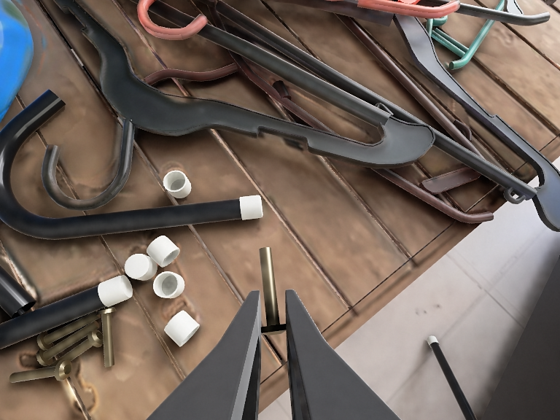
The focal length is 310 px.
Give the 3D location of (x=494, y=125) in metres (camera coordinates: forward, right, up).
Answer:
(0.213, 0.146, 0.058)

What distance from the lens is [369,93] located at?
213 millimetres

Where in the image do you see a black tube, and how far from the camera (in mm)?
[104, 297], 171 mm

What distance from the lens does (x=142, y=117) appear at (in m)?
0.205

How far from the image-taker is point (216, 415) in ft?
0.172

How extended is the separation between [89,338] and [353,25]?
0.906 feet

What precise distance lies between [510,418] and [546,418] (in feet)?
0.162

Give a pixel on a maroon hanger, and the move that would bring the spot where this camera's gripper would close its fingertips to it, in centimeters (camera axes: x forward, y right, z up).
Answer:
[451,182], offset (9.5, 11.6, 5.1)

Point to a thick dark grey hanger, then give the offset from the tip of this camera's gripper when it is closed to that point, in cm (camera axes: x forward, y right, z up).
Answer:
(168, 121), offset (9.3, -7.0, 9.1)

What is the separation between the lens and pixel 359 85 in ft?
0.705

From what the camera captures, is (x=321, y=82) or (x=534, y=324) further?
(x=534, y=324)

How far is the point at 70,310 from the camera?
0.169 meters

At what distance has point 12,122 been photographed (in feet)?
0.663

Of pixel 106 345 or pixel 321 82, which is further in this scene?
pixel 321 82

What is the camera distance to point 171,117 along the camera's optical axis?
20.5 cm

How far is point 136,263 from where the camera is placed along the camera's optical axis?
176 mm

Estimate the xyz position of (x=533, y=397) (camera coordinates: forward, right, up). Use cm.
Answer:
(38.1, 31.0, -22.9)

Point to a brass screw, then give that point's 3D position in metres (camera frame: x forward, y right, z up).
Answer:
(270, 283), at (0.113, -0.004, -0.027)

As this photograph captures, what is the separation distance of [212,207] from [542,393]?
1.503ft

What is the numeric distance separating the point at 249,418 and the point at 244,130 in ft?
0.518

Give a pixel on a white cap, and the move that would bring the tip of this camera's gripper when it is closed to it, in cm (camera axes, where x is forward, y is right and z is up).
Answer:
(168, 284), offset (7.4, -6.4, -1.1)

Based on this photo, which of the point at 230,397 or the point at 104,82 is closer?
the point at 230,397
